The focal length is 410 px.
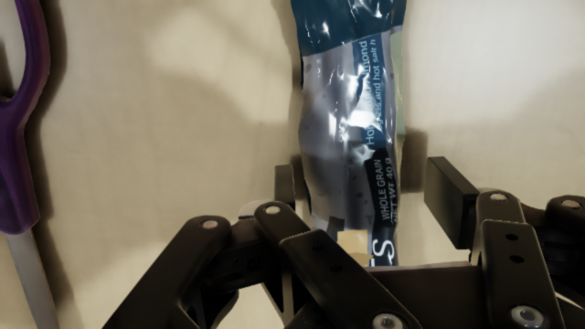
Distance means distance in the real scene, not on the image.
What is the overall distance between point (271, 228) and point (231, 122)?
67 millimetres

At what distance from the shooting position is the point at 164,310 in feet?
0.281

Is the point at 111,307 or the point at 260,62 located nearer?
the point at 260,62

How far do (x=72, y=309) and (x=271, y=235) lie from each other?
0.478ft

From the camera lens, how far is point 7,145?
157mm

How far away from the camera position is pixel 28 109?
0.509 feet

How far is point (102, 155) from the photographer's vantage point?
0.171 meters

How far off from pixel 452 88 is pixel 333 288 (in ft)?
0.376

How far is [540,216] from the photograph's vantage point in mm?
124

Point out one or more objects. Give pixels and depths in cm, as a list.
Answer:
- purple scissors [28,12]: 14.0 cm

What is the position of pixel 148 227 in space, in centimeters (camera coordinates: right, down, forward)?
(-6.5, 2.8, 18.4)

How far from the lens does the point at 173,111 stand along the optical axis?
0.541 feet

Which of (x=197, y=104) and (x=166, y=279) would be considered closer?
(x=166, y=279)

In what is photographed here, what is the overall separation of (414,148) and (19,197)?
0.165 meters

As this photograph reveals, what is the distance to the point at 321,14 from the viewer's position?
13.9cm

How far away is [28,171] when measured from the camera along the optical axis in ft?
0.552

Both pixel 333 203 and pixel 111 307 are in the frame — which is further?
pixel 111 307

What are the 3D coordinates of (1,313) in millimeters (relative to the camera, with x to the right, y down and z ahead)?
(-143, 73, 200)
